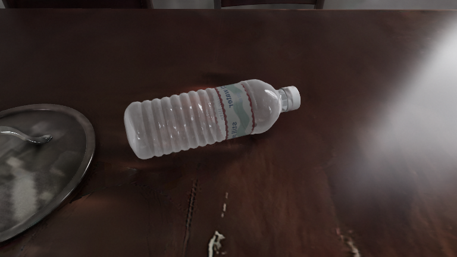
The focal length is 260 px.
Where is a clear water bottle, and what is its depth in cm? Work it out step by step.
Position in the image: (196, 119)
Endpoints: (126, 133), (287, 101)
Span in the image = √((287 - 126)² + (133 - 101)²) = 164 px
True span ≈ 17.9 cm
Depth = focal length × true span / span in the image = 260 × 17.9 / 164 = 28.4 cm
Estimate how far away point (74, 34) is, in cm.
50.0
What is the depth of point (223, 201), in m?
0.262
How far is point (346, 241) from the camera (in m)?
0.234
